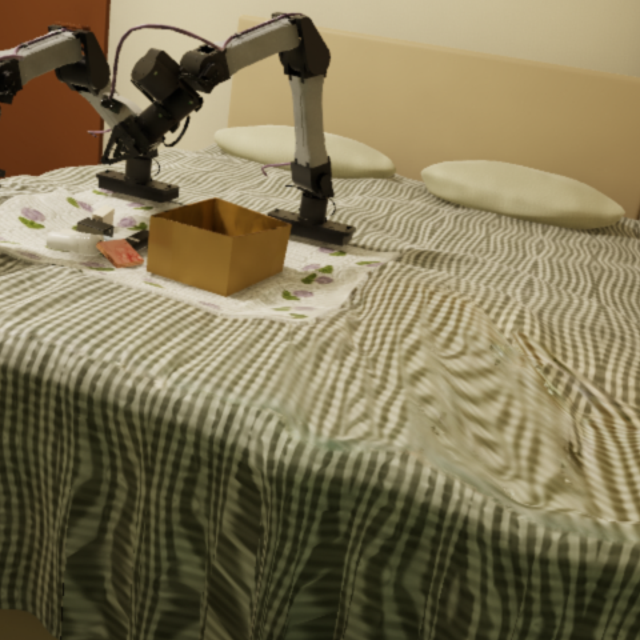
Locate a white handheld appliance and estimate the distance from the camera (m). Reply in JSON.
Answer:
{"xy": [79, 244], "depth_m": 1.485}

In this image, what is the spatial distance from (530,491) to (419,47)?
2063mm

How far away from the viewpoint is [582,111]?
2.499 m

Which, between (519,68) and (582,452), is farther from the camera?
(519,68)

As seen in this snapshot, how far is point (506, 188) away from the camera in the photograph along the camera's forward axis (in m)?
2.249

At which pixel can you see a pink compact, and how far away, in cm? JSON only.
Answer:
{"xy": [114, 248], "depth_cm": 147.4}

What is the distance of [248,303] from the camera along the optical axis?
1.331 meters

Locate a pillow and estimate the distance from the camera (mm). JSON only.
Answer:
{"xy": [512, 192], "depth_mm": 2239}

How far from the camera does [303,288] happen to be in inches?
57.35

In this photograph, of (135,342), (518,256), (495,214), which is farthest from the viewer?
(495,214)

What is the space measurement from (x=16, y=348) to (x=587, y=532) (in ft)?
2.513

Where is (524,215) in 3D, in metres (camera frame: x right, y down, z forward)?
(0.614, -0.314, 2.233)

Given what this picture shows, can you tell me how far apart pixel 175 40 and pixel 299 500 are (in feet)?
8.214

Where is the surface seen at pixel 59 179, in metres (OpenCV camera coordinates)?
(-0.669, -0.361, 1.909)

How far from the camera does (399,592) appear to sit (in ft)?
3.118

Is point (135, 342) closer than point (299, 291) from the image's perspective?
Yes

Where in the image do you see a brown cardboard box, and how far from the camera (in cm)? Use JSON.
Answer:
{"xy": [192, 254], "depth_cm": 137.9}

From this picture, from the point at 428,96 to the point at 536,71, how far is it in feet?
1.242

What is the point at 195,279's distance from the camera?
139.2 cm

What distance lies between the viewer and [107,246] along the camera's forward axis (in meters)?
1.469

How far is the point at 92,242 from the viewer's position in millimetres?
1486
